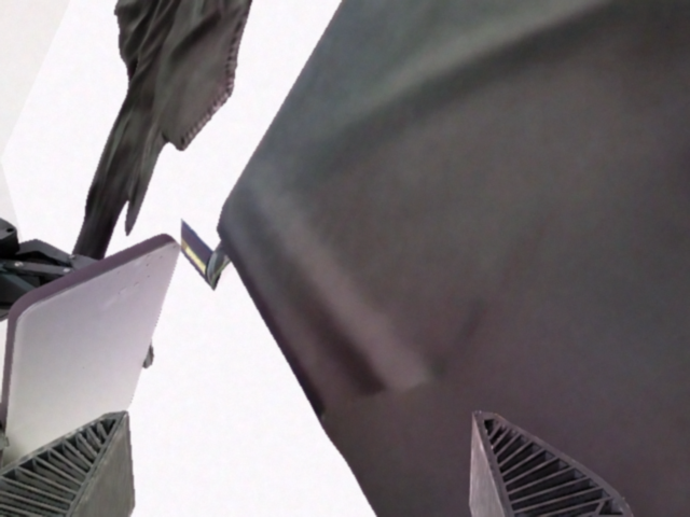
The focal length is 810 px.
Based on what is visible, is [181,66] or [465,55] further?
[181,66]

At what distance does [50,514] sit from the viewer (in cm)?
15.7

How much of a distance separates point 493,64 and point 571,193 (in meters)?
0.099

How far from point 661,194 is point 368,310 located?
0.530 ft

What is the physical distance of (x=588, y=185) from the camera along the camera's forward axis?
315 millimetres

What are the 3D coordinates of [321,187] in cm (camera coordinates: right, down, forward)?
(-1.4, -4.2, 48.7)

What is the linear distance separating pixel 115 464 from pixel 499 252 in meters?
0.205

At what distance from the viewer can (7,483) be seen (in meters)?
0.165

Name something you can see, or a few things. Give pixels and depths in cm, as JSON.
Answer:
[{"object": "small angular bracket", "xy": [210, 274], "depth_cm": 56.6}, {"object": "black garment", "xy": [169, 91], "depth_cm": 78.6}]

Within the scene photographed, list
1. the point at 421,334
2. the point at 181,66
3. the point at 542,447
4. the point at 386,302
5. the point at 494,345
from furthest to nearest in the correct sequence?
the point at 181,66 > the point at 386,302 > the point at 421,334 > the point at 494,345 > the point at 542,447

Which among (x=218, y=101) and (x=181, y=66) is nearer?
(x=218, y=101)

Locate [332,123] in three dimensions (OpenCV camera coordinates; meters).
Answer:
(-0.008, -0.084, 0.504)

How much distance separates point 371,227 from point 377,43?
131 mm

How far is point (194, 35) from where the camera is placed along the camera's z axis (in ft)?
2.550

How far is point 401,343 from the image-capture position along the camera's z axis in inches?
14.74

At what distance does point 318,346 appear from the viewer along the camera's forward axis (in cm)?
42.4

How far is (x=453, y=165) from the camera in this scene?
15.30 inches

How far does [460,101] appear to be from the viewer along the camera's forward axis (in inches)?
15.79
